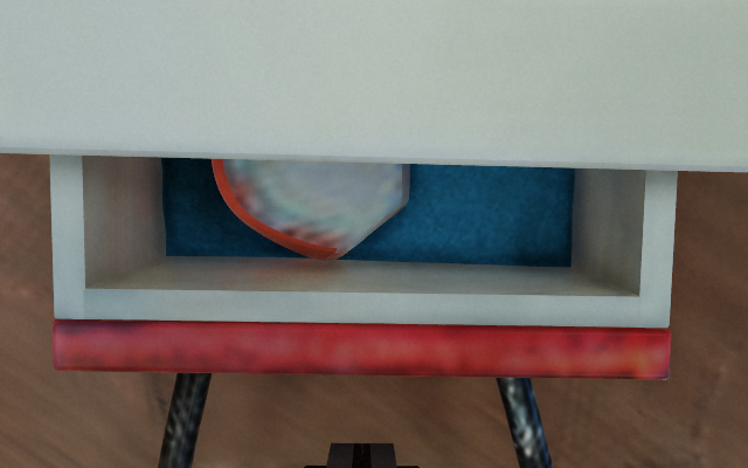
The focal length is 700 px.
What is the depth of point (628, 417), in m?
0.216
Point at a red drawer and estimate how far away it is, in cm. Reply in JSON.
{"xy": [616, 269], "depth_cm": 13.8}
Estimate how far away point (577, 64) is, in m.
0.106
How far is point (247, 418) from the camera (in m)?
0.216
